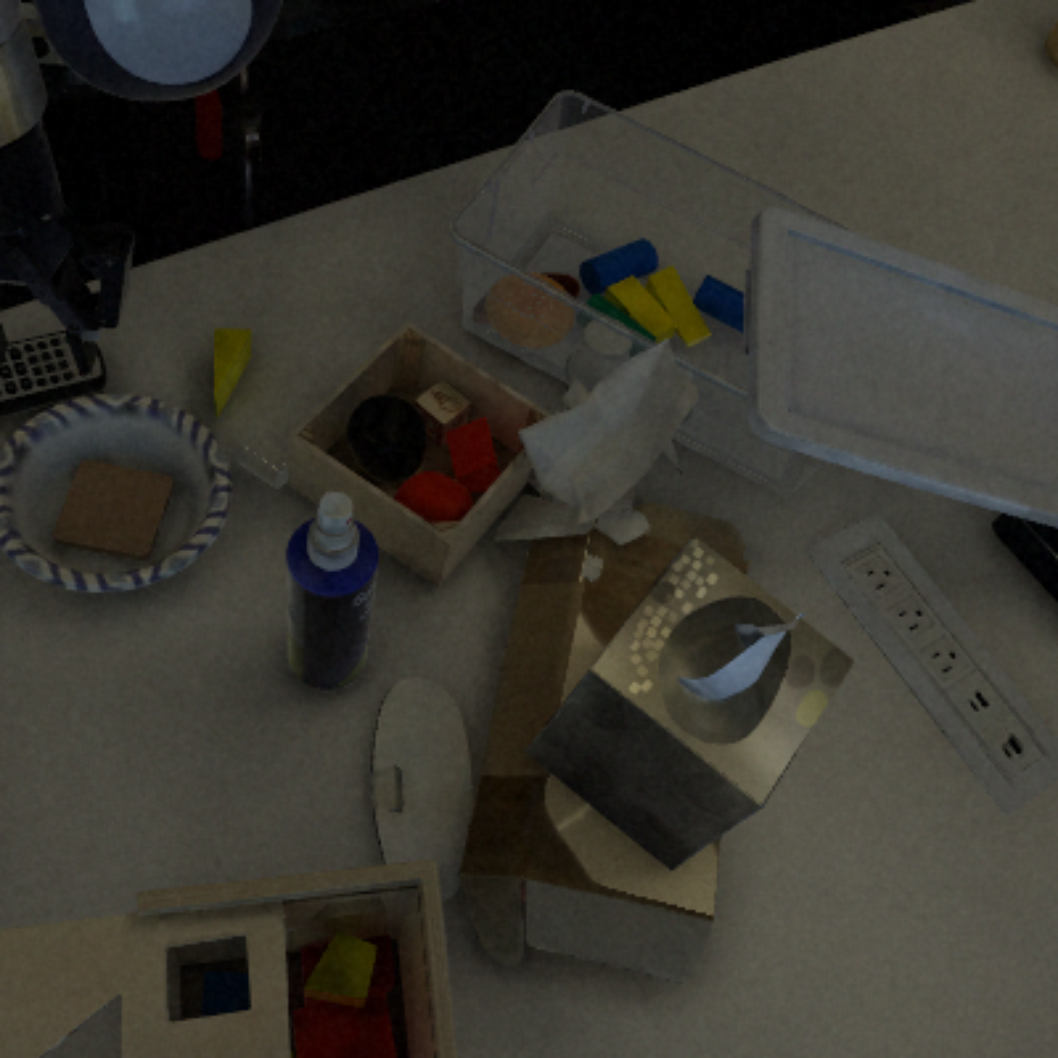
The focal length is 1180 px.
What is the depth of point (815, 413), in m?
0.797
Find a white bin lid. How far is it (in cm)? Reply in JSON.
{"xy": [815, 339], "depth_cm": 82.6}
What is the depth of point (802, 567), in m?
0.885
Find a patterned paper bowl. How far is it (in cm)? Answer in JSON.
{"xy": [19, 482], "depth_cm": 76.1}
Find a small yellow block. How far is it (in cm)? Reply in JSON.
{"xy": [234, 355], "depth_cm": 83.8}
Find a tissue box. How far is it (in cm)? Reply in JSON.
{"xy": [728, 749], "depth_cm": 60.0}
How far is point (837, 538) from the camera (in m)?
0.904
